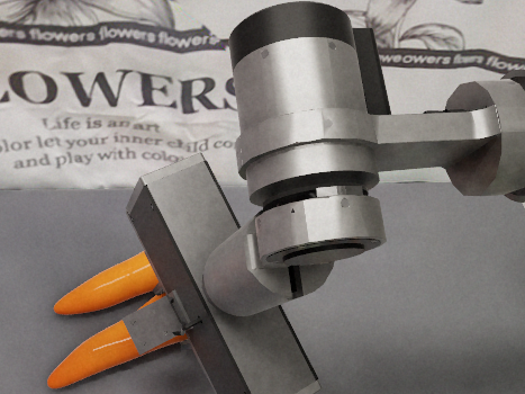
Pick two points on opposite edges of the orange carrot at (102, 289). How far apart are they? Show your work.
Physical size ≈ 3.0 cm
Opposite edges: (95, 274), (111, 306)
Apparent size = √((111 - 95)² + (306 - 274)²) = 36 px
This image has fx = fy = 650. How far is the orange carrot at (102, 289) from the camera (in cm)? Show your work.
Distance from the camera = focal length · physical size / apparent size = 650 · 3.0 / 36 = 54.2 cm
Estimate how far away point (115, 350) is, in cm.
51.8
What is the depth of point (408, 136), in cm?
25.8
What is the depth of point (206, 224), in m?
0.387
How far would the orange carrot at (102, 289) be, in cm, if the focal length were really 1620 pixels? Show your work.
Distance from the camera = focal length · physical size / apparent size = 1620 · 3.0 / 36 = 135.0 cm
